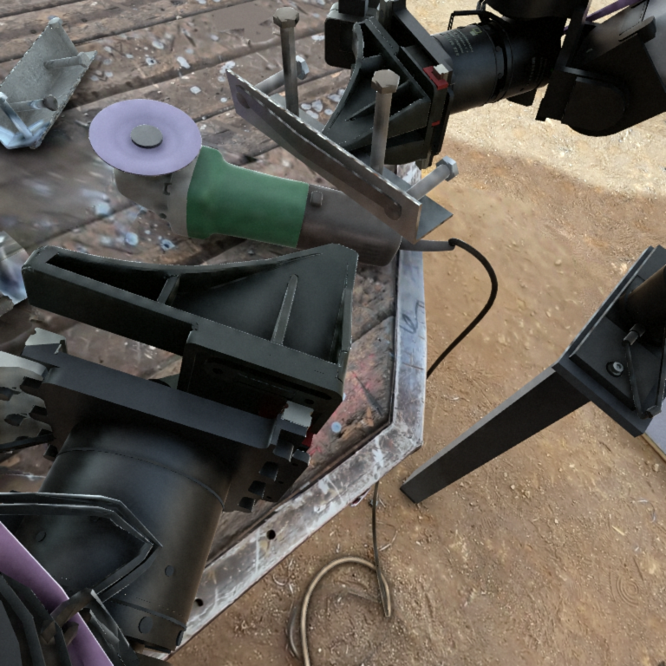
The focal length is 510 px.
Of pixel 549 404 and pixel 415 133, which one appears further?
pixel 549 404

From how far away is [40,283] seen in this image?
0.149m

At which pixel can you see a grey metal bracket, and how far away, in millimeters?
(48,68), 563 millimeters

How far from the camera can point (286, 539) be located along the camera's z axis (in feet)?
1.283

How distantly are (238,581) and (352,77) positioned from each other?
36.7 cm

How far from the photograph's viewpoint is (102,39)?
0.626 meters

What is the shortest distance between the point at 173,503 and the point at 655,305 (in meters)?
0.491

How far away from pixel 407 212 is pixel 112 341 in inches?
11.31

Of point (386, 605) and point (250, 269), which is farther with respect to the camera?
point (386, 605)

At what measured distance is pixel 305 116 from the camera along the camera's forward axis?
36.4 centimetres

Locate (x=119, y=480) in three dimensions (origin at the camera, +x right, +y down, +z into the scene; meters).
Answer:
(-0.061, 0.042, 0.147)

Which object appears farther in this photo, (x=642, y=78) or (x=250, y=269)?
(x=642, y=78)

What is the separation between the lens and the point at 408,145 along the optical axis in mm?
360

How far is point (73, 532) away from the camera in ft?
0.453

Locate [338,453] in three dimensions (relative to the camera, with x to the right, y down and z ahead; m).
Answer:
(0.005, 0.102, 0.433)

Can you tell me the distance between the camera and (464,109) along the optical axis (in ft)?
1.287

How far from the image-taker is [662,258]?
22.55 inches

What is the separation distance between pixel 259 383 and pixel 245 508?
2.86 inches

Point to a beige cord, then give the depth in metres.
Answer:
(386, 602), 1.062 metres

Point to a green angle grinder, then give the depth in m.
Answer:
(202, 206), 0.456 m
